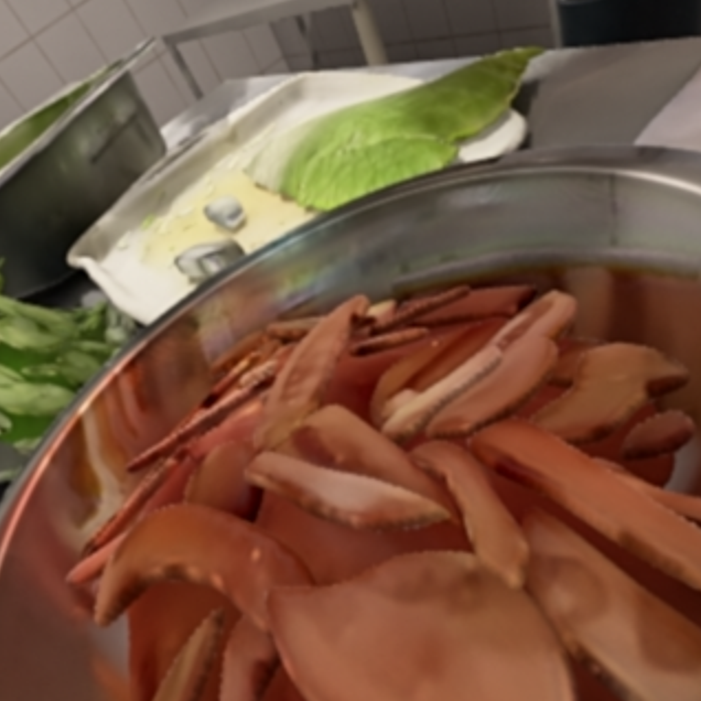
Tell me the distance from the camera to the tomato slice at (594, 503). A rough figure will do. 10cm
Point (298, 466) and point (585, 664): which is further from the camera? point (298, 466)
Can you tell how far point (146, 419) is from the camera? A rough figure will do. 23cm
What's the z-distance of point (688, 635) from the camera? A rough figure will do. 8cm
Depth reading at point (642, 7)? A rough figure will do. 66cm
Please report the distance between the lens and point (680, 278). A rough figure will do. 16cm
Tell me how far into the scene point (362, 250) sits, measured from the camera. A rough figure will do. 25cm
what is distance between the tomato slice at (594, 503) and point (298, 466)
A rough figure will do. 7cm
